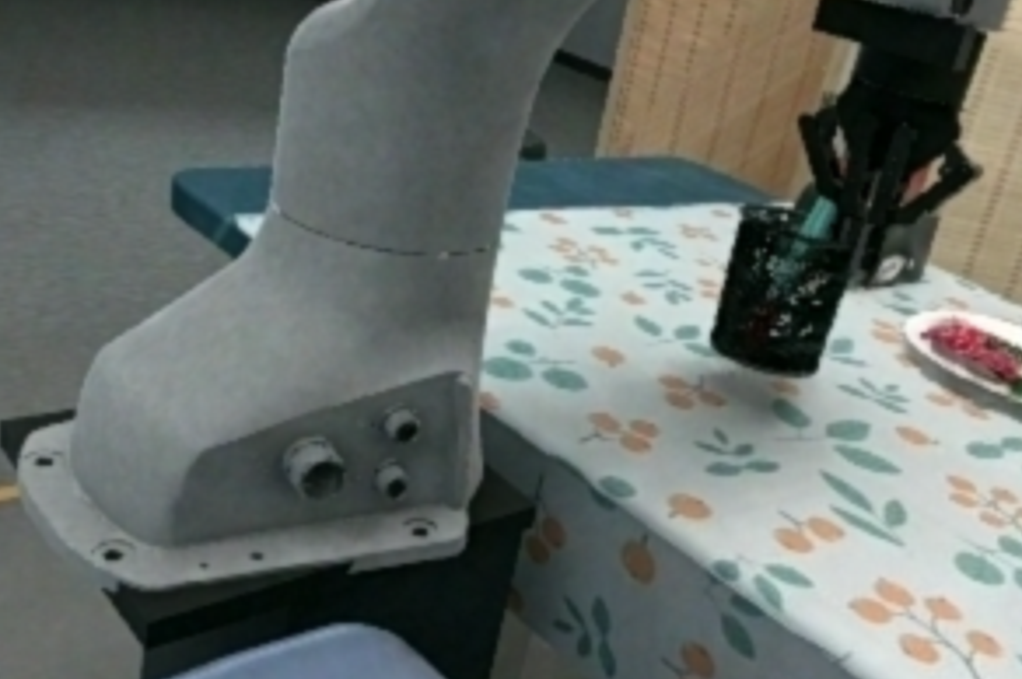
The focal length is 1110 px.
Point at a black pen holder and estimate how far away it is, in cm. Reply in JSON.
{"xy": [803, 362], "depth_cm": 77.2}
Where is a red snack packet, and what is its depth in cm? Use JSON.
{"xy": [1016, 362], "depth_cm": 95.7}
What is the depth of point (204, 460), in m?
0.462
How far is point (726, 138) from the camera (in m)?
1.648
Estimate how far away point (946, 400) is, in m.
0.890
